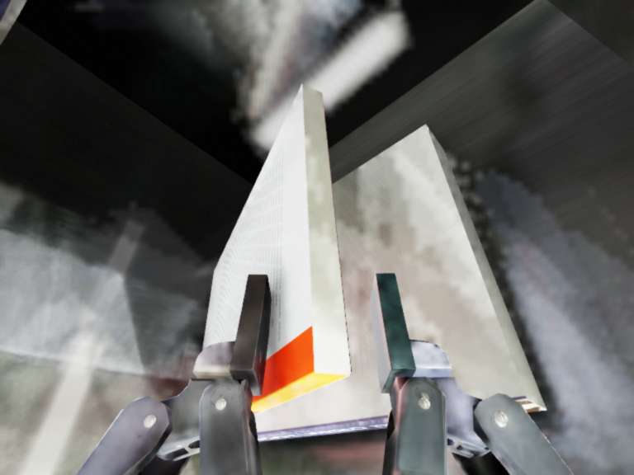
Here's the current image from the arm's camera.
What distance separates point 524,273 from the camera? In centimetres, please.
Roughly 17.5 centimetres.
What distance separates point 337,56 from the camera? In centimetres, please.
Roughly 29.7 centimetres.
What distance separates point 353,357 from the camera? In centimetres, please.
Roughly 18.5 centimetres.
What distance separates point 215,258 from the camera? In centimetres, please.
Roughly 32.7 centimetres.
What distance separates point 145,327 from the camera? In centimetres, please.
Roughly 24.9 centimetres.
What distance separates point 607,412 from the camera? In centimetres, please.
Roughly 13.1 centimetres.
